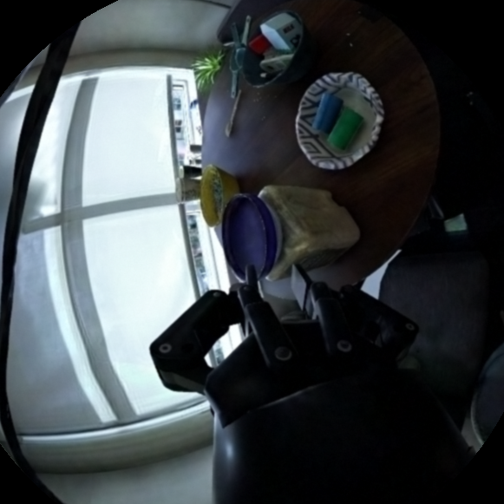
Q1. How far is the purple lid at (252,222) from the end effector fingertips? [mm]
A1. Approximately 74 millimetres.

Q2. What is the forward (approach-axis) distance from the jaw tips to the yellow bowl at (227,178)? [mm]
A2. Around 377 millimetres forward.

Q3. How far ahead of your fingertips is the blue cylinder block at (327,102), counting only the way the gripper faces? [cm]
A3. 11.8 centimetres more.

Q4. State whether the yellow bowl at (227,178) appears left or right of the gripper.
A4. Left, I think.

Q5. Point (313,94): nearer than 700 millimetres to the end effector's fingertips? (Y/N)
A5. Y

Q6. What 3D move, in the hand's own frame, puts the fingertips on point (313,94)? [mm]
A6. It's 85 millimetres right, 226 millimetres up and 148 millimetres forward.

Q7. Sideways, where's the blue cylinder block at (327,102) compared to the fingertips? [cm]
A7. Should be 9.4 centimetres right.

